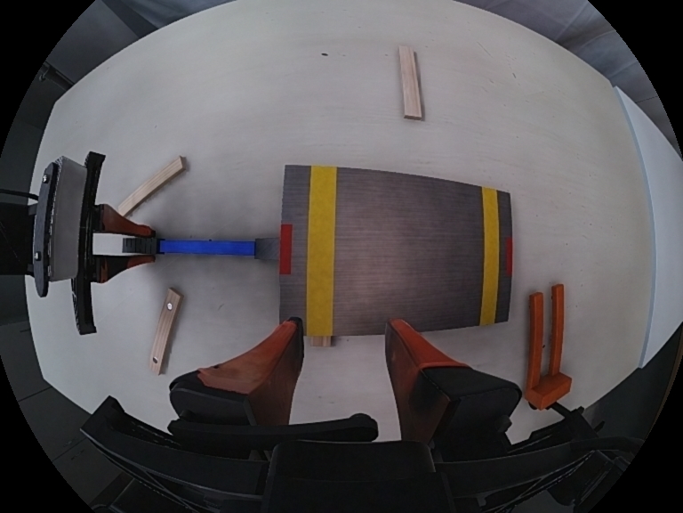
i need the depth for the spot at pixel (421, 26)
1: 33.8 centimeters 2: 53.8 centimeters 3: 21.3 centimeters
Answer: 3
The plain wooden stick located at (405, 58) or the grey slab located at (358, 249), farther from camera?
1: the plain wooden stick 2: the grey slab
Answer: 1
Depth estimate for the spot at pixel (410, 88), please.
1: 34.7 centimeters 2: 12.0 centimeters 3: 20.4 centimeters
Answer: 3
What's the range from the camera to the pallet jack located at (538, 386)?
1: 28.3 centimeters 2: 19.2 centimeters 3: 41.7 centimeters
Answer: 2
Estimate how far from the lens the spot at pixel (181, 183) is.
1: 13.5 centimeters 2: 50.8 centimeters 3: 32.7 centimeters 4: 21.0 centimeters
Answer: 4
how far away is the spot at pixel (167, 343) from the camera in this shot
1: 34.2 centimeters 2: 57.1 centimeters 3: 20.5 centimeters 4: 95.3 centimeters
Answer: 3
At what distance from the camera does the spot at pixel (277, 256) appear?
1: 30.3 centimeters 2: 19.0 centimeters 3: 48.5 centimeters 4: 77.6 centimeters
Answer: 2
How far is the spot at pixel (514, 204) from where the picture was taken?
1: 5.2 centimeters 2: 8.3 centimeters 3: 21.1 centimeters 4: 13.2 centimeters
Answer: 3
